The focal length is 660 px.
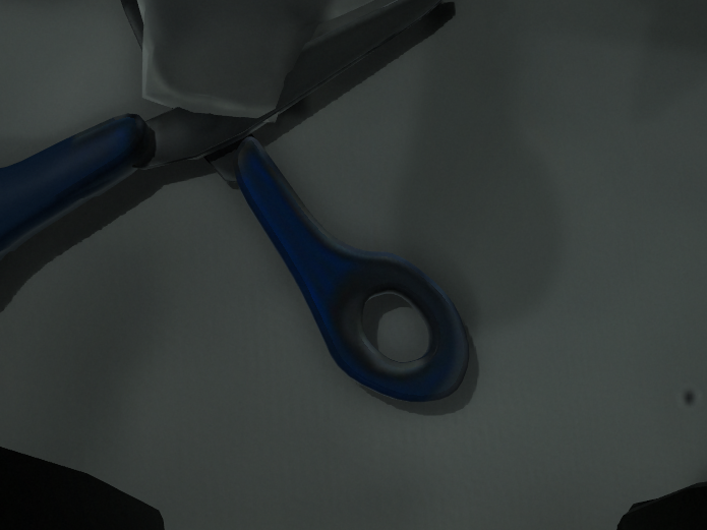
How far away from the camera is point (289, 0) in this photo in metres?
0.197

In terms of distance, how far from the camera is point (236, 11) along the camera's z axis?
195 mm

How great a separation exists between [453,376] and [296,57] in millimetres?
108

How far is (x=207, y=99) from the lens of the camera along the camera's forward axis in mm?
197

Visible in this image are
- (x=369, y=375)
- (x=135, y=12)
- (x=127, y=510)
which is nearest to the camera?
(x=127, y=510)

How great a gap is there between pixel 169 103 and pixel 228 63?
22 mm

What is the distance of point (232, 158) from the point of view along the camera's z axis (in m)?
0.202

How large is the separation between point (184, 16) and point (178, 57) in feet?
0.040

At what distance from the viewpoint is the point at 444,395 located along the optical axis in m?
0.184

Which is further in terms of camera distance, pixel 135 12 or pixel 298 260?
pixel 135 12

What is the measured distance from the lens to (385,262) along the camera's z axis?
0.624 feet

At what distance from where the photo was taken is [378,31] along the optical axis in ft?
0.676

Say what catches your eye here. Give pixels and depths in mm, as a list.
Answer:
- blue handled scissors [6,199]: 188 mm

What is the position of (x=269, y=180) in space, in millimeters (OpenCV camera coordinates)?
(-25, -25, 193)

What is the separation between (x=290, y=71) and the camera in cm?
20.3

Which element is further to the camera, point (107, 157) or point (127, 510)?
point (107, 157)

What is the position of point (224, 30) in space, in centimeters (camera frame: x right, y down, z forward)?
(-3.9, -7.0, 19.5)
